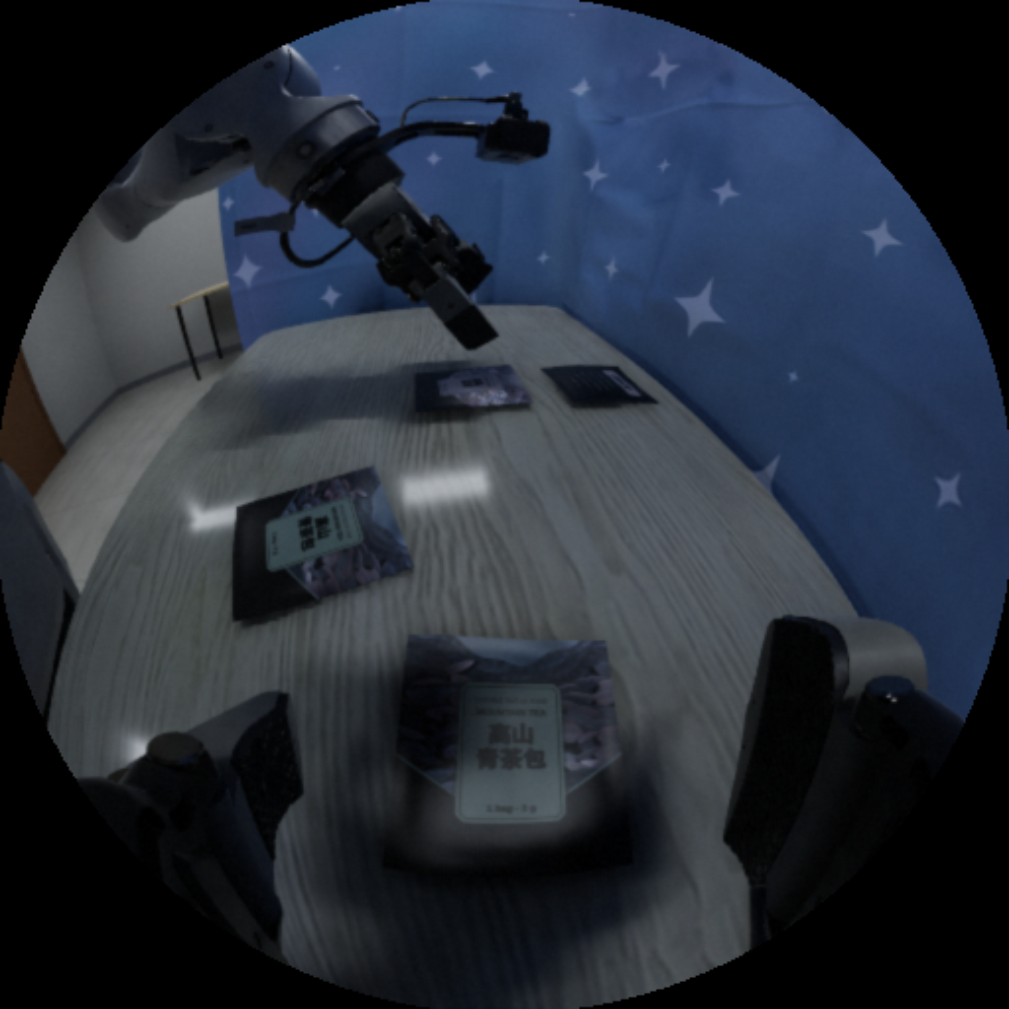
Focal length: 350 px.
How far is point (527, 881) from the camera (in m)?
0.066
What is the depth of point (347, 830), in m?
0.073
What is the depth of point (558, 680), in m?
0.117
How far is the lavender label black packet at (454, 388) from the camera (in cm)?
29.1
